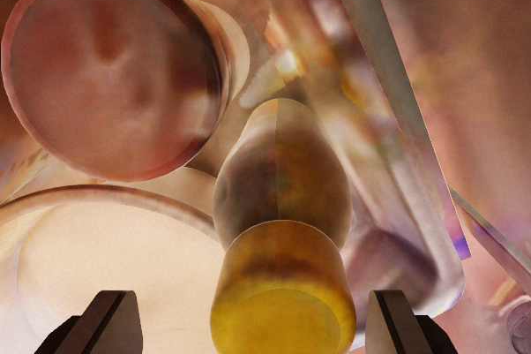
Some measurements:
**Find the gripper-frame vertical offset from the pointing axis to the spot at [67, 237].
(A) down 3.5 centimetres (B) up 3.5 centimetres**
A

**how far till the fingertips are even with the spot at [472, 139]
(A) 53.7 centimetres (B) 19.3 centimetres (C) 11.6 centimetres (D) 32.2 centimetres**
C

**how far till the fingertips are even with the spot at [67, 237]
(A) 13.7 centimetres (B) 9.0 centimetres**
B

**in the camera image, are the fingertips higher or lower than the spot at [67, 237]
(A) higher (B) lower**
B

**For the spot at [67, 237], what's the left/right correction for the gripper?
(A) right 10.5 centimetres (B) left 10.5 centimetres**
B

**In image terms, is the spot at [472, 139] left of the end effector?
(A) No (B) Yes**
A

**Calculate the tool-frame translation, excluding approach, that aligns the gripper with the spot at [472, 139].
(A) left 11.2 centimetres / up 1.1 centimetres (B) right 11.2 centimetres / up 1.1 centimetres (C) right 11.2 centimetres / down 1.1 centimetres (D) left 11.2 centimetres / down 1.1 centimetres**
B

